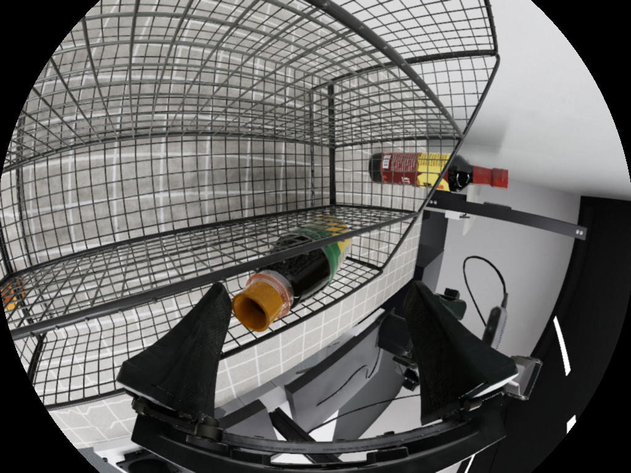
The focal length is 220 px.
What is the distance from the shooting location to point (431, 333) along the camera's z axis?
85 mm

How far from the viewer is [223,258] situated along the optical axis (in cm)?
22.9

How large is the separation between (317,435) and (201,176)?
29.06 inches

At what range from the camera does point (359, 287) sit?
0.204m

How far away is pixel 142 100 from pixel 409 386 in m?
0.426

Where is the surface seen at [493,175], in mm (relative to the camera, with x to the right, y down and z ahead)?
(259, -89, 238)

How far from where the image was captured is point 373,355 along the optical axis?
0.525 metres

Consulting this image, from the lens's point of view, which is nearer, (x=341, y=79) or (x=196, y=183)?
(x=341, y=79)

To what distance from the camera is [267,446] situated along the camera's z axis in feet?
0.167

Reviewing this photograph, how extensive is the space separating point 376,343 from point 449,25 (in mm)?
700

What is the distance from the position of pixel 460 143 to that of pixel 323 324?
35.6 centimetres

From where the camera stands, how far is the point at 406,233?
20.8 cm

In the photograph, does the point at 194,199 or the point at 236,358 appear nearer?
the point at 194,199

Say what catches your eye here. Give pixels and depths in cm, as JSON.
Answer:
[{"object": "black wire rack", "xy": [393, 54], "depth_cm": 4.9}]

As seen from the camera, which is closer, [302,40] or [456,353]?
[456,353]

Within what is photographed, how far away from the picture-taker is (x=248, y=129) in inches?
8.50

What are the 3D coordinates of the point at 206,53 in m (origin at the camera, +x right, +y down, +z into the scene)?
(-0.114, -0.191, 0.154)

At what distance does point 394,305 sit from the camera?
3.524ft
